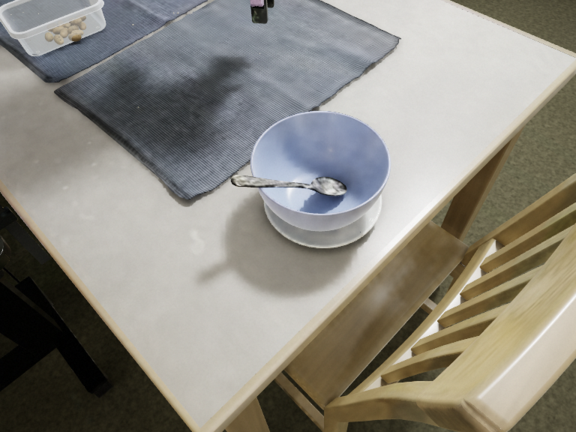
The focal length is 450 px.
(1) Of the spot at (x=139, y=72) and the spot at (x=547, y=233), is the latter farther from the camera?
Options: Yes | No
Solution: No
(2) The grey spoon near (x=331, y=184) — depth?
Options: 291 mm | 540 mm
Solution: 540 mm
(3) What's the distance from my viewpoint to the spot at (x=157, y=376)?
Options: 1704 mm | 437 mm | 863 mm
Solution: 437 mm
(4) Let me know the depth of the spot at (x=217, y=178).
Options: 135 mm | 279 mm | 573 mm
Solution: 573 mm
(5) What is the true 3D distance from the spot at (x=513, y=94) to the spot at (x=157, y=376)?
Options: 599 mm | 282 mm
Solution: 599 mm
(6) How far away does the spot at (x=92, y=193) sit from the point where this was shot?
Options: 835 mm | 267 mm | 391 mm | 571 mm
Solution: 571 mm
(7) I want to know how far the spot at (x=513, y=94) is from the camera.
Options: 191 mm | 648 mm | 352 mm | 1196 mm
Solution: 648 mm
